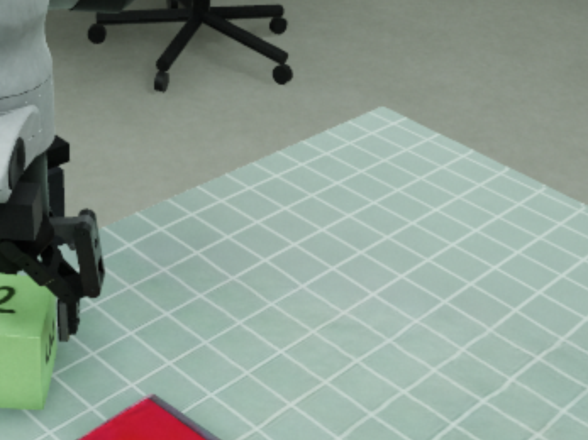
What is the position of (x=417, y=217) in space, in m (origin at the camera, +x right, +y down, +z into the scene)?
(0.123, -0.002, 0.986)

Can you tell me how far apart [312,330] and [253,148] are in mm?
1786

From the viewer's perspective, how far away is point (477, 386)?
2.565 ft

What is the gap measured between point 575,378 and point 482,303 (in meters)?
0.110

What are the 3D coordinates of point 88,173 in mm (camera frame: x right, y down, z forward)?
(-501, -113, 2375)

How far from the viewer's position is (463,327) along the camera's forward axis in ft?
2.771

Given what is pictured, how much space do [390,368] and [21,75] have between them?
38.2 centimetres

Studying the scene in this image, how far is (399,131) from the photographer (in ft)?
3.733

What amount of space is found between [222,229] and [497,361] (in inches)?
11.19

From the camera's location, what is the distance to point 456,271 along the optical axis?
0.914m

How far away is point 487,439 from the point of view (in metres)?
0.733

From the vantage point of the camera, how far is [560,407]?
30.46 inches

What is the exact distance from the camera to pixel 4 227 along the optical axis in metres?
0.567

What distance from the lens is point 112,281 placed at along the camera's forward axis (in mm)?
838

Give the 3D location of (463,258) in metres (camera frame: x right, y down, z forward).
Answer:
(0.160, 0.037, 0.935)

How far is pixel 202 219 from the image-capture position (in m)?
0.938
